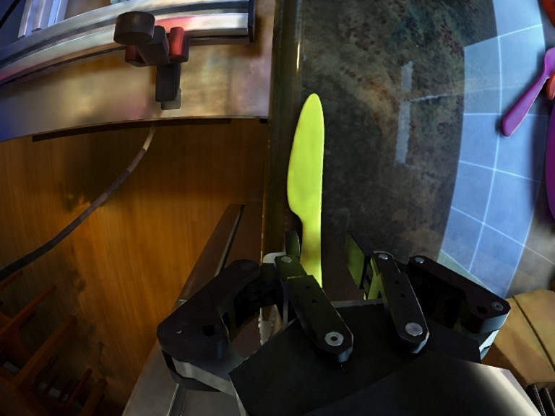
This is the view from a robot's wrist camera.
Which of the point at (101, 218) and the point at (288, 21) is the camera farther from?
The point at (101, 218), it's more distant.
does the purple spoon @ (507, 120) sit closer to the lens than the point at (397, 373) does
Nope.
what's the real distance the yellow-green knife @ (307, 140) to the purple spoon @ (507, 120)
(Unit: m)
Straight line: 0.174 m.
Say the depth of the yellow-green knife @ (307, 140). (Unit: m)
0.156 m from the camera.
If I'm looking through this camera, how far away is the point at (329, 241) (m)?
Looks like 0.179 m.
